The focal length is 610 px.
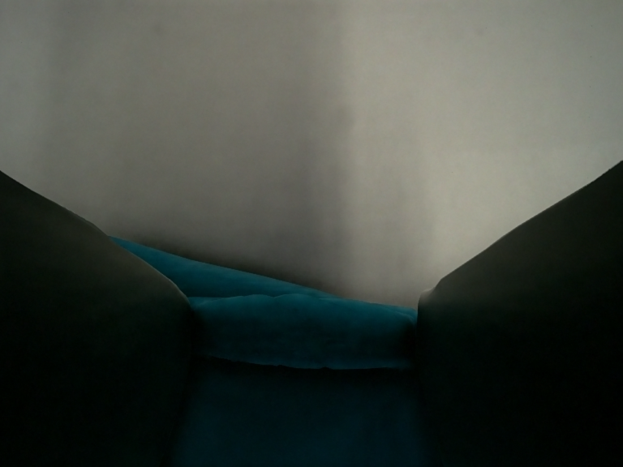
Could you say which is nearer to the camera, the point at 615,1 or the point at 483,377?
the point at 483,377

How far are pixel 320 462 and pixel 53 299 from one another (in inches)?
2.20

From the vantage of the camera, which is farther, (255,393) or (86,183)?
(86,183)

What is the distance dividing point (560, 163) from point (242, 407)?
0.080 metres

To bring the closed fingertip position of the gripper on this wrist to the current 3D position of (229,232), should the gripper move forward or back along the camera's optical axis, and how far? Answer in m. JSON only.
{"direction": "forward", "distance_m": 0.028}

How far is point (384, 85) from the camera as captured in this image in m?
0.127

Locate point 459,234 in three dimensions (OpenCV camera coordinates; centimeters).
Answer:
(2.9, 0.0, 11.9)

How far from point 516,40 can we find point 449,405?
88 mm

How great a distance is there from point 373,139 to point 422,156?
10 millimetres

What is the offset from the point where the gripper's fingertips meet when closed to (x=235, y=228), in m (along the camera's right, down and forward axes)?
(-0.014, -0.008, 0.028)

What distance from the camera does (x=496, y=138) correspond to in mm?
124

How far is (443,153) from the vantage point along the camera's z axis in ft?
0.404

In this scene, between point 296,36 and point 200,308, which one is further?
point 296,36

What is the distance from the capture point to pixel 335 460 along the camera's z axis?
0.297 feet

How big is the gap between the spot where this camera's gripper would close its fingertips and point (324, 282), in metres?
0.026

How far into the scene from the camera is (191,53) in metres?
0.128

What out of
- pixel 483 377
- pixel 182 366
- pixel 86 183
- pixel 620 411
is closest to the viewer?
pixel 620 411

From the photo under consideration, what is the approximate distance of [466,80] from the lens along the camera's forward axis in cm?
12.8

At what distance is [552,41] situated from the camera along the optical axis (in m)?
0.131

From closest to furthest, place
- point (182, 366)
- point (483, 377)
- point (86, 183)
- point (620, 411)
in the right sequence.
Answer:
point (620, 411), point (483, 377), point (182, 366), point (86, 183)

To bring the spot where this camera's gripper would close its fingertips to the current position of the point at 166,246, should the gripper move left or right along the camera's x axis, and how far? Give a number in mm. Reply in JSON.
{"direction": "left", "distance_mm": 27}

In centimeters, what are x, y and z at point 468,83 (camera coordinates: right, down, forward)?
(3.3, -3.1, 12.8)

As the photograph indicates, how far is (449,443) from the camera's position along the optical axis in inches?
2.97

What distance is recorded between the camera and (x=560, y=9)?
0.436 ft

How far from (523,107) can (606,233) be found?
9.5cm

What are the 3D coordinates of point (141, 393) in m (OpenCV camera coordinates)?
(-0.020, 0.018, 0.070)
